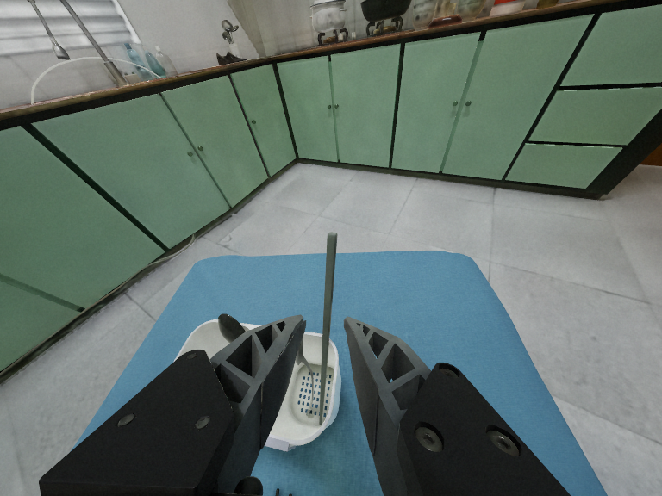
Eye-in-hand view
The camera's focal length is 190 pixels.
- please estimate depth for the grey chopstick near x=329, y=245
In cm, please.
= 13.9
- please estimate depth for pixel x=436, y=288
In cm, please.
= 33.9
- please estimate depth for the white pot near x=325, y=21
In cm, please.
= 130.1
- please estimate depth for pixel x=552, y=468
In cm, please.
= 19.5
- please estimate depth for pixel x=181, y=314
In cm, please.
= 36.3
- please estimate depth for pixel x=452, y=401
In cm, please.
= 4.8
